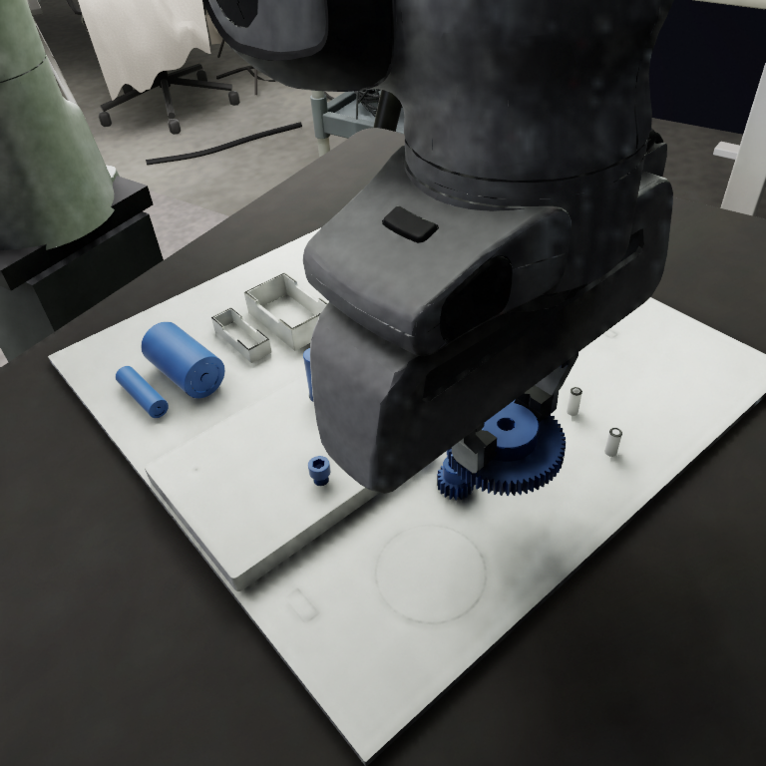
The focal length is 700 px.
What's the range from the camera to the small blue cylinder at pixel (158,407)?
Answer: 47.9 centimeters.
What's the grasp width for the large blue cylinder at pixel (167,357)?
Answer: 3.2 centimeters.
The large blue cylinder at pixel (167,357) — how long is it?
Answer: 6.6 centimeters.
